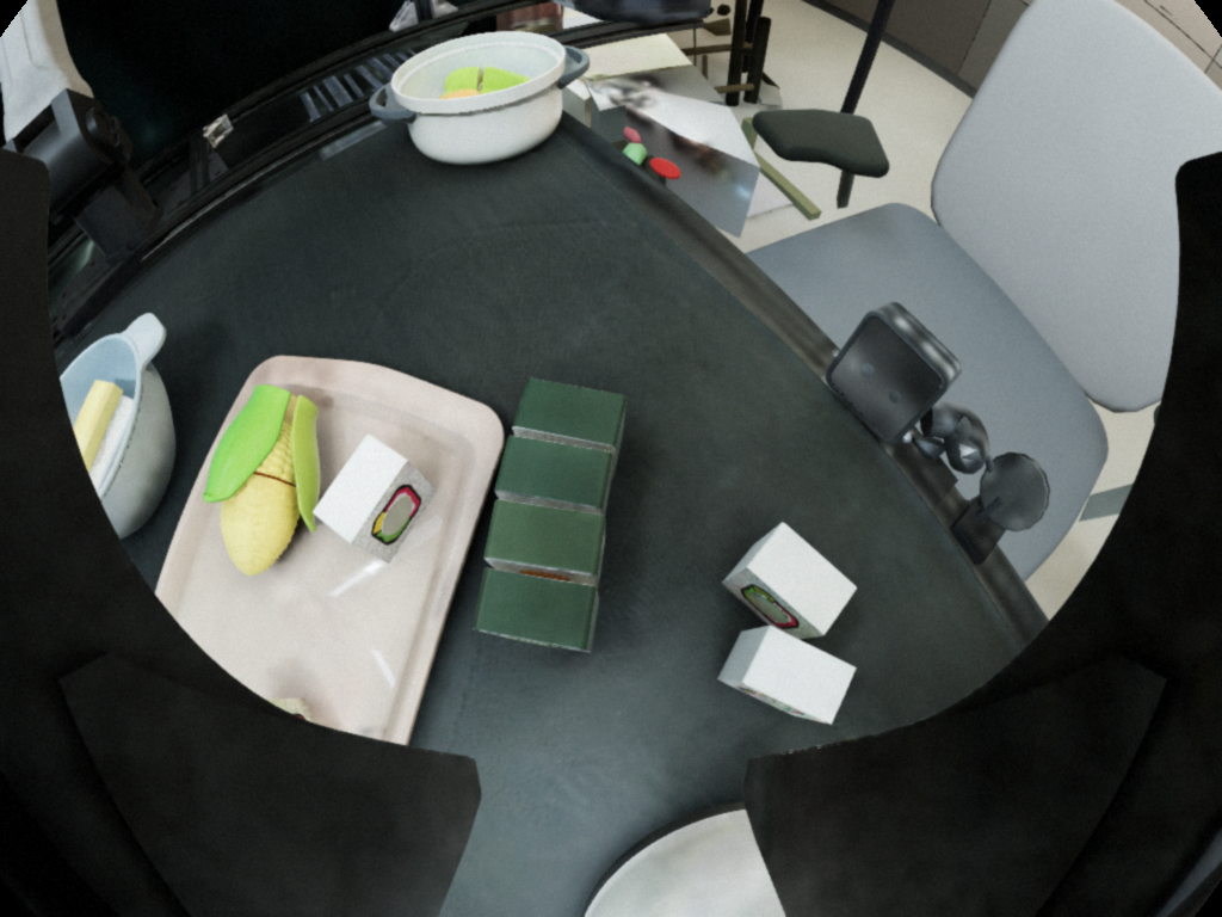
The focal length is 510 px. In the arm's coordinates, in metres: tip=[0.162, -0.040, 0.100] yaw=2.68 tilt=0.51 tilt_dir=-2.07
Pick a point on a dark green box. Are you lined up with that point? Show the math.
Dark green box: at (536, 611)
Spot straight below the gripper: (606, 727)
Error right in the picture ≈ -0.023 m
Error up in the picture ≈ 0.041 m
Picture right, in the arm's axes = (cos(yaw), sin(yaw)) = (cos(2.68), sin(2.68)) = (-0.895, 0.445)
Picture up, in the arm's axes = (-sin(yaw), cos(yaw)) = (-0.445, -0.895)
Move = error right * picture right + error up * picture up = -0.023 * (-0.895, 0.445) + 0.041 * (-0.445, -0.895) = (0.002, -0.047) m
Target = tip + move = (0.162, -0.040) + (0.002, -0.047) = (0.164, -0.087) m
Length of the move = sqrt(0.002^2 + (-0.047)^2) = 0.047 m
Lined up (within 0.02 m)? 0.047 >= 0.02, so no
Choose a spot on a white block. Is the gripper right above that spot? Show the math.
White block: at (809, 669)
Spot straight below the gripper: (606, 727)
Error right in the picture ≈ 0.066 m
Error up in the picture ≈ 0.020 m
Picture right, in the arm's axes = (cos(yaw), sin(yaw)) = (cos(2.68), sin(2.68)) = (-0.895, 0.445)
Picture up, in the arm's axes = (-sin(yaw), cos(yaw)) = (-0.445, -0.895)
Move = error right * picture right + error up * picture up = 0.066 * (-0.895, 0.445) + 0.020 * (-0.445, -0.895) = (-0.068, 0.011) m
Target = tip + move = (0.162, -0.040) + (-0.068, 0.011) = (0.094, -0.029) m
Length of the move = sqrt((-0.068)^2 + 0.011^2) = 0.069 m
Lined up (within 0.02 m)? 0.069 >= 0.02, so no
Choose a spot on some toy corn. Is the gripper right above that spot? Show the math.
Toy corn: at (253, 444)
Spot straight below the gripper: (606, 727)
Error right in the picture ≈ -0.141 m
Error up in the picture ≈ 0.096 m
Picture right, in the arm's axes = (cos(yaw), sin(yaw)) = (cos(2.68), sin(2.68)) = (-0.895, 0.445)
Picture up, in the arm's axes = (-sin(yaw), cos(yaw)) = (-0.445, -0.895)
Move = error right * picture right + error up * picture up = -0.141 * (-0.895, 0.445) + 0.096 * (-0.445, -0.895) = (0.083, -0.149) m
Target = tip + move = (0.162, -0.040) + (0.083, -0.149) = (0.245, -0.189) m
Length of the move = sqrt(0.083^2 + (-0.149)^2) = 0.171 m
Lined up (within 0.02 m)? 0.171 >= 0.02, so no
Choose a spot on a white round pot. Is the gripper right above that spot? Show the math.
White round pot: at (468, 131)
Spot straight below the gripper: (606, 727)
Error right in the picture ≈ -0.086 m
Error up in the picture ≈ 0.310 m
Picture right, in the arm's axes = (cos(yaw), sin(yaw)) = (cos(2.68), sin(2.68)) = (-0.895, 0.445)
Picture up, in the arm's axes = (-sin(yaw), cos(yaw)) = (-0.445, -0.895)
Move = error right * picture right + error up * picture up = -0.086 * (-0.895, 0.445) + 0.310 * (-0.445, -0.895) = (-0.061, -0.316) m
Target = tip + move = (0.162, -0.040) + (-0.061, -0.316) = (0.101, -0.356) m
Length of the move = sqrt((-0.061)^2 + (-0.316)^2) = 0.322 m
Lined up (within 0.02 m)? 0.322 >= 0.02, so no
